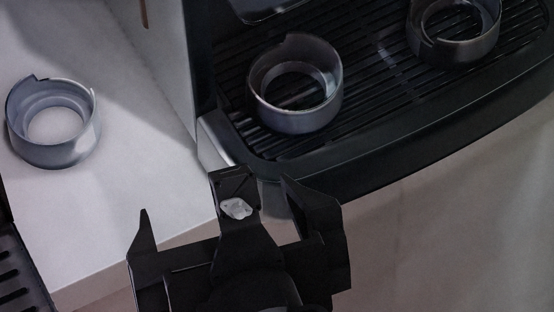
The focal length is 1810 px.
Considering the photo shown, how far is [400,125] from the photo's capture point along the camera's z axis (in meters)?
1.35

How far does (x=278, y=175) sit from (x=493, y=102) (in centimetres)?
17.8

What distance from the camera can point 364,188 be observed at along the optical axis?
1376 mm

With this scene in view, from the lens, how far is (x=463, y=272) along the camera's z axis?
5.753ft

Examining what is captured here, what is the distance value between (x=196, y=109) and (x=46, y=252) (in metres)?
0.16

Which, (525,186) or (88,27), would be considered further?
(525,186)

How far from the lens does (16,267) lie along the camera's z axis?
1.26 m

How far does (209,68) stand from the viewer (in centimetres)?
131.5

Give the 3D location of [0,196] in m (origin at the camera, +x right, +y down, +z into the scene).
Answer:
(-0.188, 0.028, 1.237)

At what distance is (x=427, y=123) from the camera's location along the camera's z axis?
1.35 meters

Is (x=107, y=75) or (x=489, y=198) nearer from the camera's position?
(x=107, y=75)

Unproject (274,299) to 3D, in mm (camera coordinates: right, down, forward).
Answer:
(-1, 86, 1087)

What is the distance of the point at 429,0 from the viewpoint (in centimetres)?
140.4

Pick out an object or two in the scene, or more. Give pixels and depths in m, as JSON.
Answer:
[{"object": "grey ring", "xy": [37, 94], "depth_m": 1.431}, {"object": "drip tray grid", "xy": [263, 44], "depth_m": 1.391}]

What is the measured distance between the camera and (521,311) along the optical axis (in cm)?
190.1

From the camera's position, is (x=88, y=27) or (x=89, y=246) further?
(x=88, y=27)

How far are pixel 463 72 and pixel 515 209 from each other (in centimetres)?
33.9
